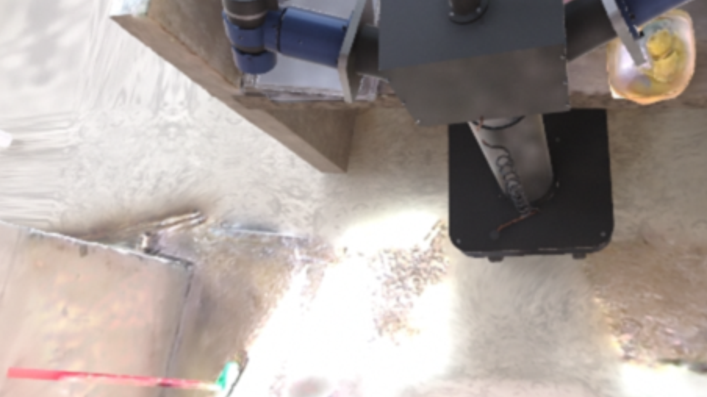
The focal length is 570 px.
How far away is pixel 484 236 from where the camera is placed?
67.77 inches

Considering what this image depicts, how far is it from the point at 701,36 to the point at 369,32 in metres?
0.802

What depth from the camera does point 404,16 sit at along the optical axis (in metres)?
0.938

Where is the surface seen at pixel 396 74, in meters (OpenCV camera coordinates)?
(0.071, -0.201, 0.939)

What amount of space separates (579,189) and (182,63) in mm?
1165

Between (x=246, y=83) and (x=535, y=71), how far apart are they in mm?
978

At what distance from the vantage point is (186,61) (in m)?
1.562

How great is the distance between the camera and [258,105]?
1775 millimetres

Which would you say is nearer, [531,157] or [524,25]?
[524,25]

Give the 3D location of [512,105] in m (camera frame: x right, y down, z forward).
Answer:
(0.288, -0.168, 1.028)

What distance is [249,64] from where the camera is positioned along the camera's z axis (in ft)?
3.747

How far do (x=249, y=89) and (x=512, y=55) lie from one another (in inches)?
38.22

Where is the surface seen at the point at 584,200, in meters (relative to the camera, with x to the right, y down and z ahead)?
(0.676, 0.006, 1.635)

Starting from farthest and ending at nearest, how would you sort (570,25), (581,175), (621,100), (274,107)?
1. (274,107)
2. (581,175)
3. (621,100)
4. (570,25)

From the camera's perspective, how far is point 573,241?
1.617 meters

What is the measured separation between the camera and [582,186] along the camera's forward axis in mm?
1648

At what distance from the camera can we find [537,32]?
0.844 meters

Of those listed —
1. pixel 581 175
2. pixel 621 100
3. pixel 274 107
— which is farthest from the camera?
pixel 274 107

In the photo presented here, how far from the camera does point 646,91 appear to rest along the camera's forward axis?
1.232 metres

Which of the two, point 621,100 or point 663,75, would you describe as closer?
point 663,75

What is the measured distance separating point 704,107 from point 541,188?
0.460m

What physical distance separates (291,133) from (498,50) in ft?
3.968

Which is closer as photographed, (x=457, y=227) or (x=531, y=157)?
(x=531, y=157)
